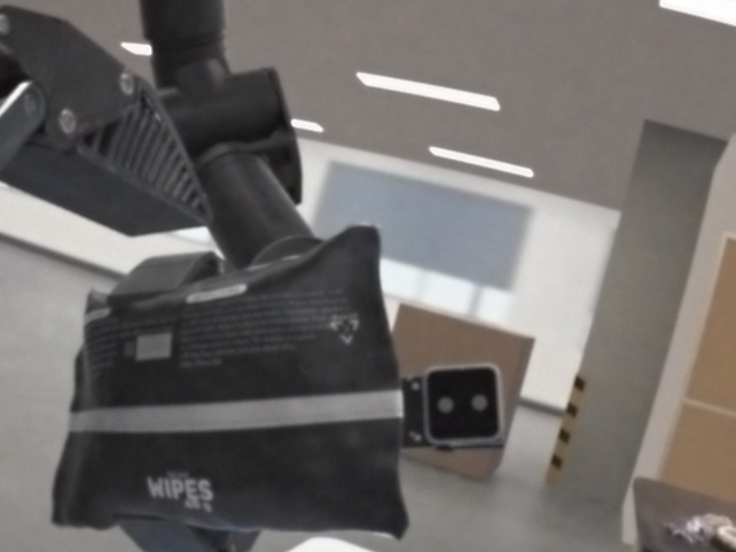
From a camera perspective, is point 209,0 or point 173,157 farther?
point 209,0

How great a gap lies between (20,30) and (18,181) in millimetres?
39

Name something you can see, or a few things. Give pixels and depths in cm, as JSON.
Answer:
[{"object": "black packet", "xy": [308, 422], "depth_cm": 19.7}]

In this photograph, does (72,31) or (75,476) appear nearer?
(72,31)

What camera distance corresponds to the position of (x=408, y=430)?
38.1 centimetres

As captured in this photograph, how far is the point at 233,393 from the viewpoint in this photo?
7.93 inches

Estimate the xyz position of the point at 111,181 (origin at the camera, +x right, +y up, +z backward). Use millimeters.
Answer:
(-55, 20, -144)

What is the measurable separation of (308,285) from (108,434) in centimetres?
8.2

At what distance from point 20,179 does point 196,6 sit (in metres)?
0.53

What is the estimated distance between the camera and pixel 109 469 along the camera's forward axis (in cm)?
21.1

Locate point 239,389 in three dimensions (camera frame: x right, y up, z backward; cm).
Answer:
(-3.8, -3.2, -20.1)

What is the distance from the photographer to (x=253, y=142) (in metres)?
0.66

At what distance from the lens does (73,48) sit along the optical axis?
0.12 metres

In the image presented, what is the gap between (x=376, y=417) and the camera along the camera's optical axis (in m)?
0.20

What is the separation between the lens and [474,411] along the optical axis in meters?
0.37

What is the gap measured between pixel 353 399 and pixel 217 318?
4.8 cm

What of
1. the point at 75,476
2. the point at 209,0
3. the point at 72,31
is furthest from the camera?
the point at 209,0

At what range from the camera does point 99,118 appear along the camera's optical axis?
0.456 ft
